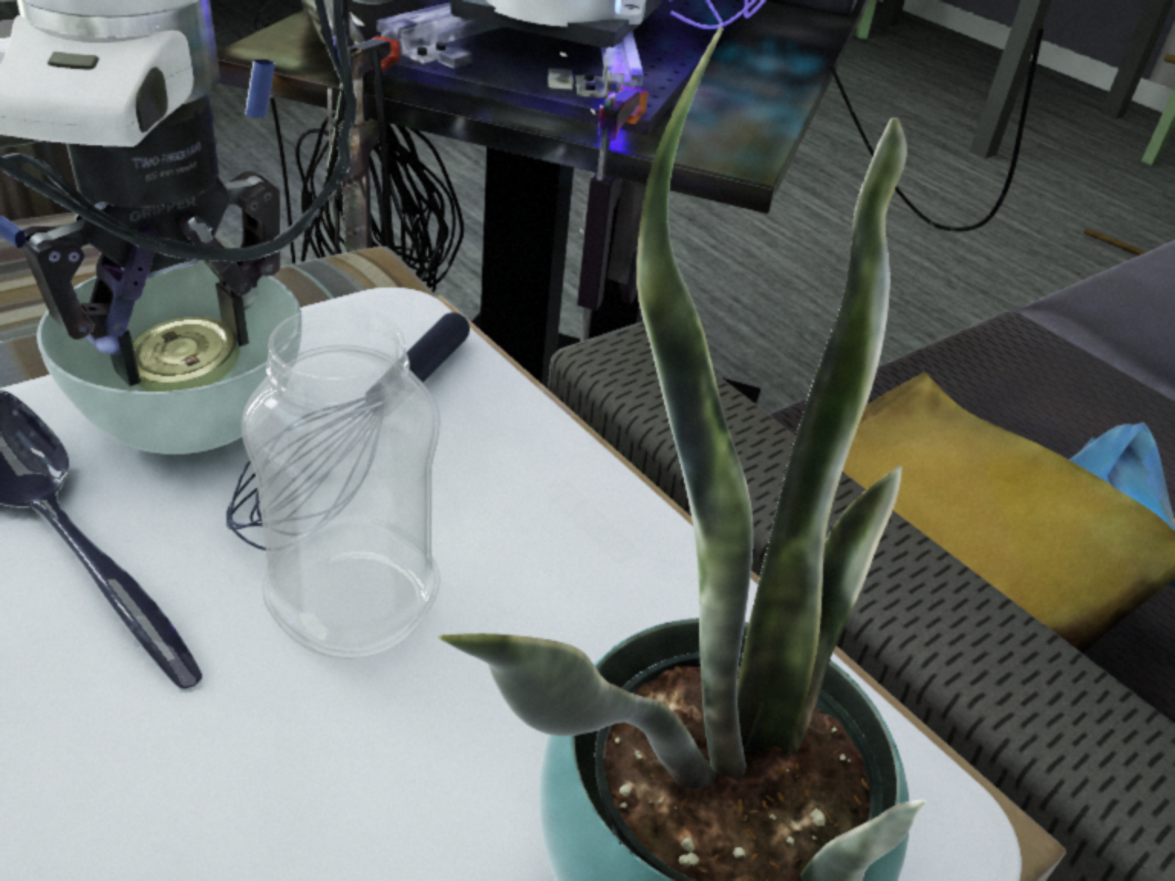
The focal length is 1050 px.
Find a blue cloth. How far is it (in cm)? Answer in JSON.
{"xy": [1143, 471], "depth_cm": 77.9}
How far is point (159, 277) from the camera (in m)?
0.687
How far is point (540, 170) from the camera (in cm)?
109.1
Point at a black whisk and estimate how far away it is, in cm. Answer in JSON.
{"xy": [435, 346], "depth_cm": 72.5}
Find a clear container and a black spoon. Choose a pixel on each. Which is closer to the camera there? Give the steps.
Clear container: pixel (366, 583), depth ≈ 50.4 cm
Black spoon: pixel (28, 467), depth ≈ 62.2 cm
Depths: 50.4 < 62.2
Closer to the camera: clear container
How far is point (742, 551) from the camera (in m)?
0.331
